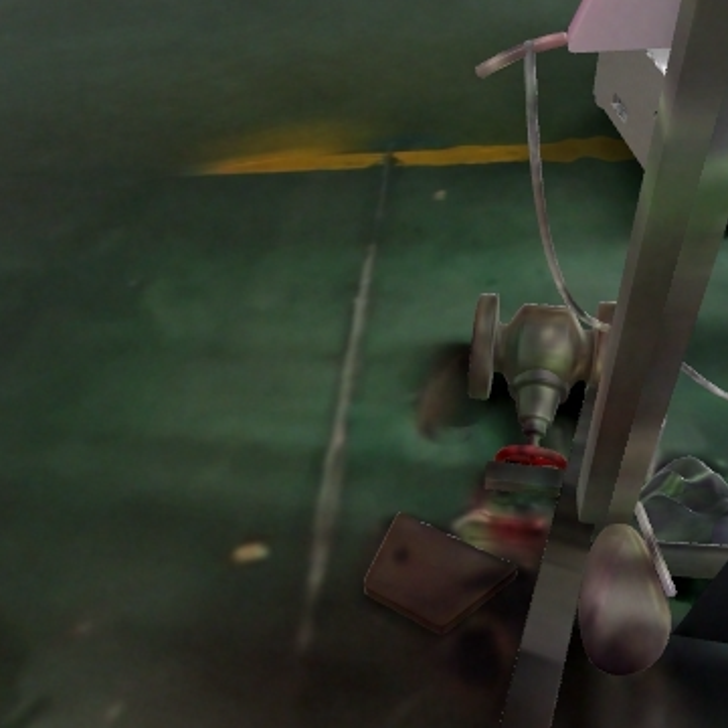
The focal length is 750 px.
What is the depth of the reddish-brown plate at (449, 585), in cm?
92.5
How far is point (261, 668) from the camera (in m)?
0.940
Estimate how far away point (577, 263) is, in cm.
132.6
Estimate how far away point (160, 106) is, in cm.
202.6
